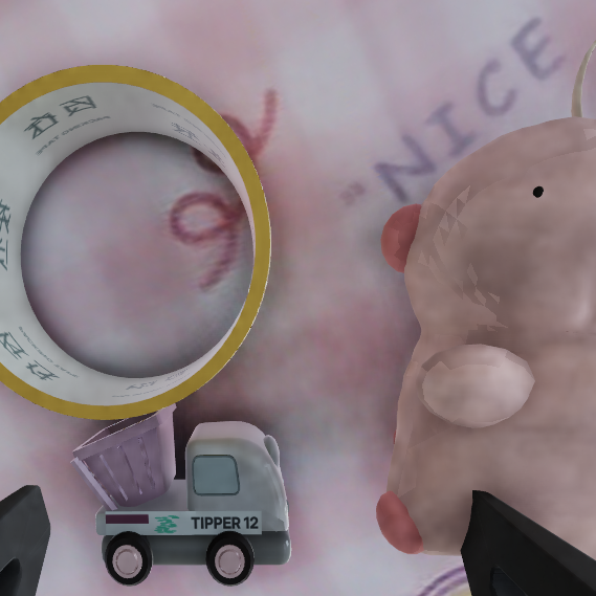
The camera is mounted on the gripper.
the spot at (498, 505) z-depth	97 millimetres
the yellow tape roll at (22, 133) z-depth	130 millimetres
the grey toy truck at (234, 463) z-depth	133 millimetres
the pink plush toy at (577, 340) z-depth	104 millimetres
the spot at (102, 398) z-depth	131 millimetres
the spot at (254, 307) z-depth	127 millimetres
